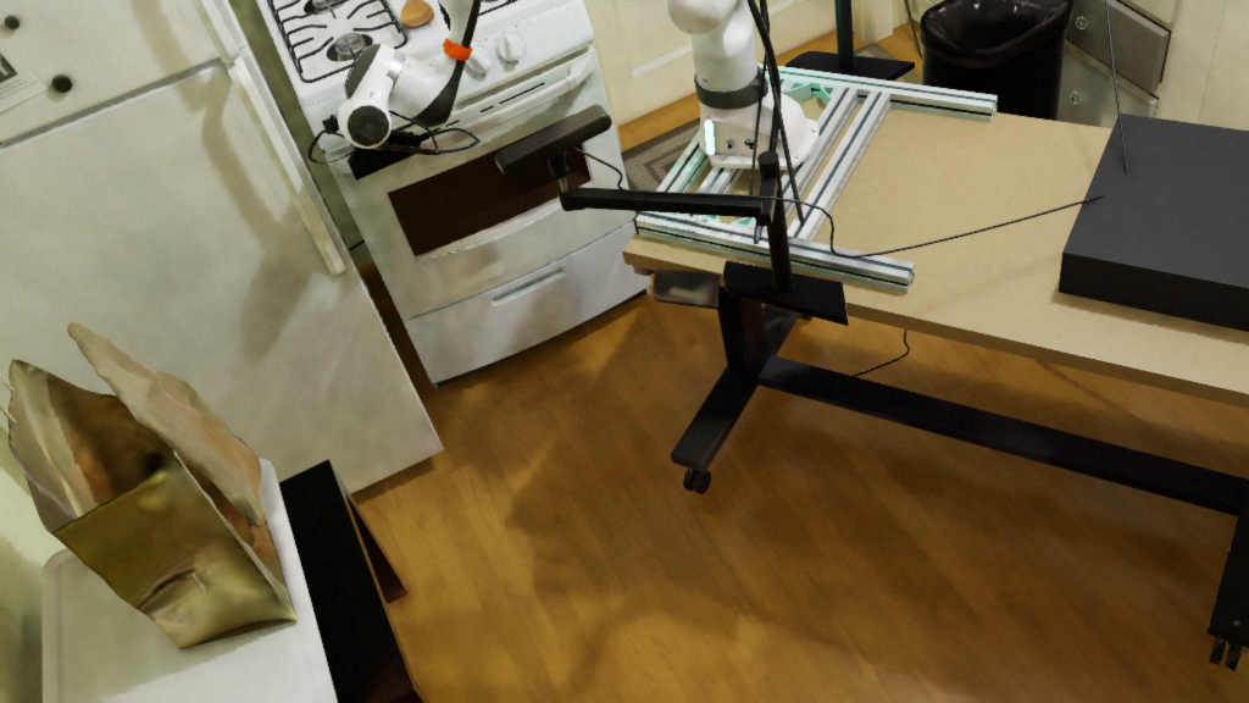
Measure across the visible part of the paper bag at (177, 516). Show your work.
Physical size ~ 57.9 cm
Edge pixels: (25, 362), (282, 624)
Size in the image = sqrt((282 - 25)**2 + (624 - 362)**2) = 367 px
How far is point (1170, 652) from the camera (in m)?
2.169
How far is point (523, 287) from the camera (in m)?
2.779
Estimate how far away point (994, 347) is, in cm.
180.9
